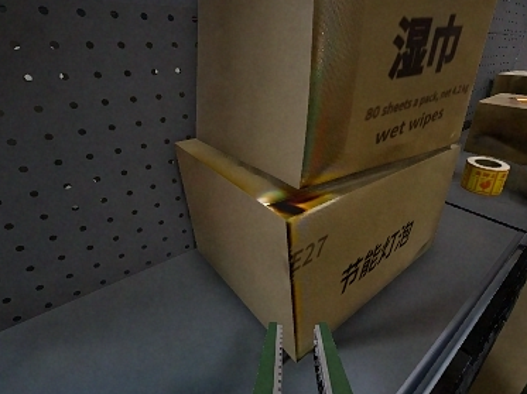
The lateral shift required before the jaws line up with the spot at (280, 116) is 1.1 centimeters to the left.
The arm brings its fingertips to the brown cardboard box at (334, 72) by translating the gripper 2.4 centimeters to the right, 16.1 centimeters up and 2.5 centimeters forward.
The remaining forward travel before the fingers are even with the spot at (280, 116) is 4.5 centimeters.
Looking down the gripper's axis, the fingertips are behind the spot at (376, 67) by 4.4 centimeters.
The left/right displacement of the spot at (376, 67) relative to the tool tip is 5.7 centimeters to the right.
In the tool frame, the up-or-down offset from the tool line to the spot at (376, 67) is 17.2 centimeters up.
